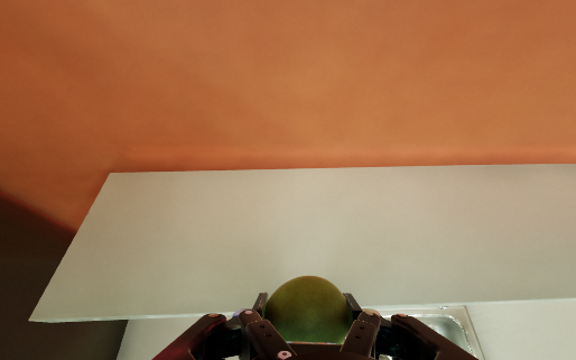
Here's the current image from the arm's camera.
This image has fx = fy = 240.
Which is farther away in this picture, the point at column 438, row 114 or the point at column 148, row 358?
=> the point at column 148, row 358
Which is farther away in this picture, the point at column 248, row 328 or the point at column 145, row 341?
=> the point at column 145, row 341
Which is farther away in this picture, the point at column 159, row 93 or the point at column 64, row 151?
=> the point at column 64, row 151
